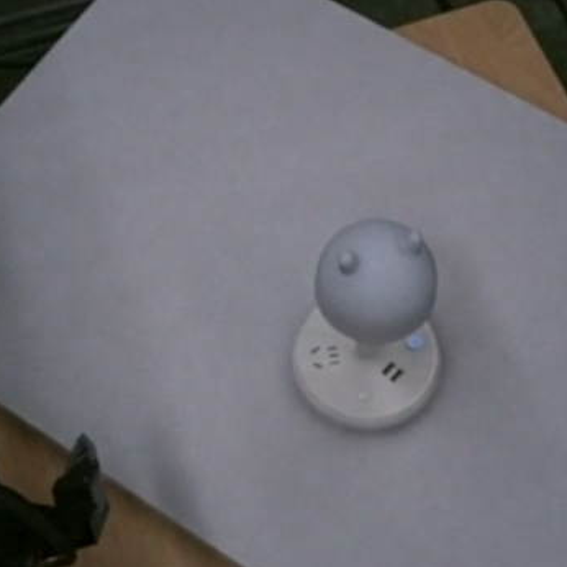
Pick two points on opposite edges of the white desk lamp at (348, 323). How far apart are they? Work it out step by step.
Real size ≈ 10.3 cm
Edge pixels: (303, 323), (429, 323)
Size in pixels = 429 − 303 = 126 px
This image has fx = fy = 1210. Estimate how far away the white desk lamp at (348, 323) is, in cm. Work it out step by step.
Distance from the camera = focal length × real size ÷ size in pixels = 1210 × 10.3 ÷ 126 = 98.9 cm
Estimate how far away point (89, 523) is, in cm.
75.3
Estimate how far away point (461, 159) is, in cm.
109.5
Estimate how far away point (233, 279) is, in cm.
103.8
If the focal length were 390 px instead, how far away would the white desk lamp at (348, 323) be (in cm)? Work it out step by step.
Distance from the camera = focal length × real size ÷ size in pixels = 390 × 10.3 ÷ 126 = 31.9 cm
